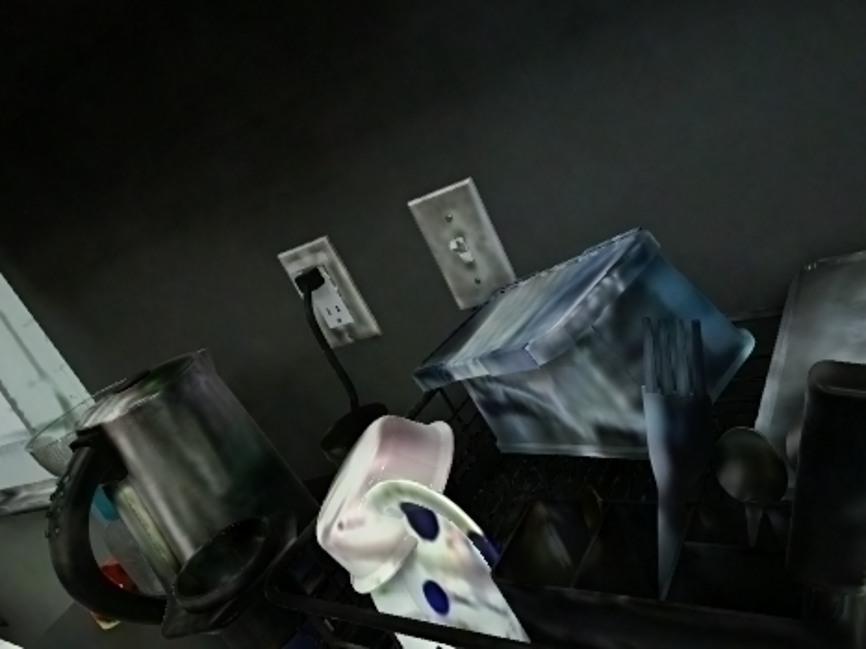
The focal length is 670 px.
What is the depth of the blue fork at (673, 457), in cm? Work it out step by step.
True size ≈ 2.7 cm
Endpoints: (650, 459), (711, 454)
Size in pixels = √((711 − 650)² + (459 − 454)²) = 61 px
Distance from the camera = focal length × true size / size in pixels = 670 × 2.7 / 61 = 29.7 cm
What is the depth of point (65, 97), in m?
0.674
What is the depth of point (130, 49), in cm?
61.8
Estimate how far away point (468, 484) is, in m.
0.592
